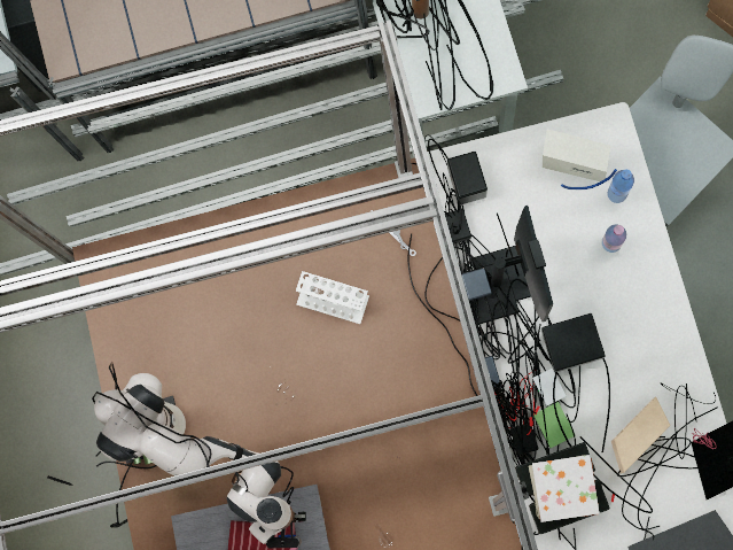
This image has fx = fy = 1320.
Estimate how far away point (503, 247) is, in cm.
434.5
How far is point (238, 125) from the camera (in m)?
5.181
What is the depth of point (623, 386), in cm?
425.4
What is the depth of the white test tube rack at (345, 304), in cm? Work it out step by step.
True size ~ 23.9 cm
Edges: (297, 287), (365, 308)
Apparent size = sqrt((365 - 297)**2 + (308 - 287)**2) = 71 px
Depth = focal length * true size / apparent size = 1320 * 23.9 / 71 = 444.3 cm
